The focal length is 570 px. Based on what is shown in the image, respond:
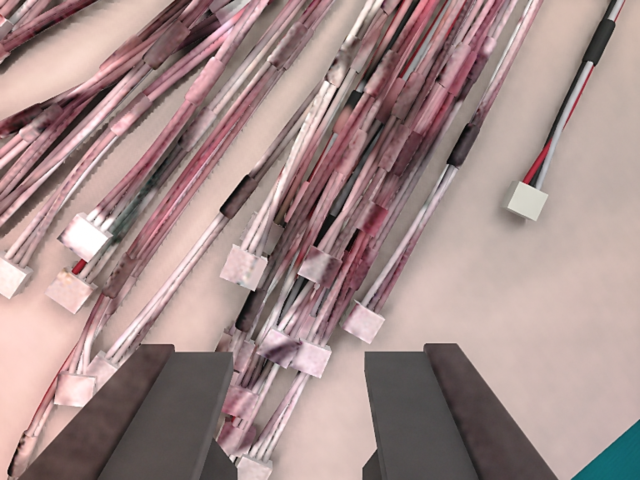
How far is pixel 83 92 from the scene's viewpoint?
10.6cm

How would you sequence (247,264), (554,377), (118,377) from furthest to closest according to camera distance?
(554,377), (247,264), (118,377)

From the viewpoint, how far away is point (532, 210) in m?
0.12

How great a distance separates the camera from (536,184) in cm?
12.0

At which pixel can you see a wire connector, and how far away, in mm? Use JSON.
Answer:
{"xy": [239, 269], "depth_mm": 105}

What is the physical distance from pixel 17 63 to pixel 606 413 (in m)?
0.14

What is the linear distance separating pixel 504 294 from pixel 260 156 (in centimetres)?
6.1

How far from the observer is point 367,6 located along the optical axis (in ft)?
0.33

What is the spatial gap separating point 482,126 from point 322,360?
0.193ft

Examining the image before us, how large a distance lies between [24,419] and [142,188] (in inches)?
2.13

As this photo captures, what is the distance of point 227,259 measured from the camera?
4.12 inches

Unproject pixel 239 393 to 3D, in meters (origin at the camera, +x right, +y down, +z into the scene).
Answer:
(-0.017, 0.032, 0.118)

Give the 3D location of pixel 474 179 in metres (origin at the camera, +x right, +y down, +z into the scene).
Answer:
(0.033, -0.013, 0.122)

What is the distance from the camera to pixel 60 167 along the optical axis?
113 millimetres

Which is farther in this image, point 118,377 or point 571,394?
point 571,394

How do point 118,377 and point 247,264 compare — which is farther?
point 247,264

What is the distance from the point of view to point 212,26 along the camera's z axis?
0.11 meters

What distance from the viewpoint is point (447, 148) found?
120 millimetres
